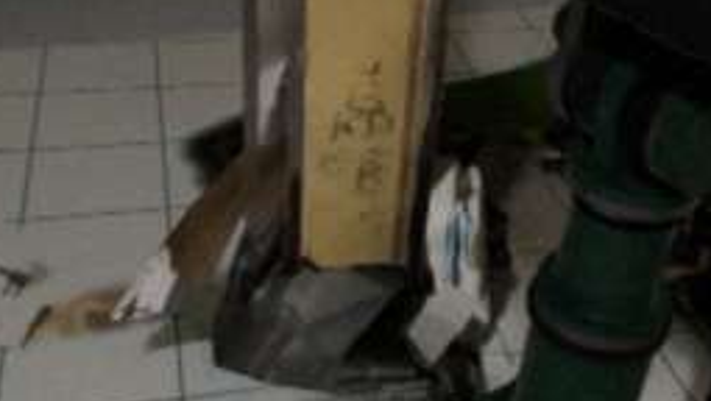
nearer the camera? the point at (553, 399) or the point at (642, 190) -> point at (642, 190)
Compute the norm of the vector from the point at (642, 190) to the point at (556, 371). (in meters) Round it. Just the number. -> 0.22
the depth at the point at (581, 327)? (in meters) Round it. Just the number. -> 0.84
